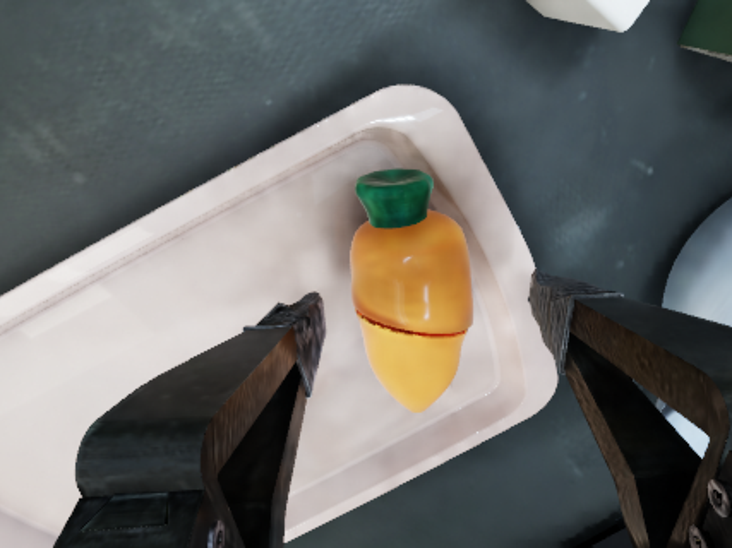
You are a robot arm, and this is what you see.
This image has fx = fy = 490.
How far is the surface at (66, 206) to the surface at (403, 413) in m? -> roughly 0.139m
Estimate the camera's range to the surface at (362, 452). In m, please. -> roughly 0.210m
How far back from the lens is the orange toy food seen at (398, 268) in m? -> roughly 0.124m
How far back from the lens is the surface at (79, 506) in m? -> roughly 0.075m
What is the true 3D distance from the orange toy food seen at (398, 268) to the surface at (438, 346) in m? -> roughly 0.029m
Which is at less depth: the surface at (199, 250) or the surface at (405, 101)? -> the surface at (405, 101)
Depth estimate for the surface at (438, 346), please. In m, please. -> roughly 0.139m
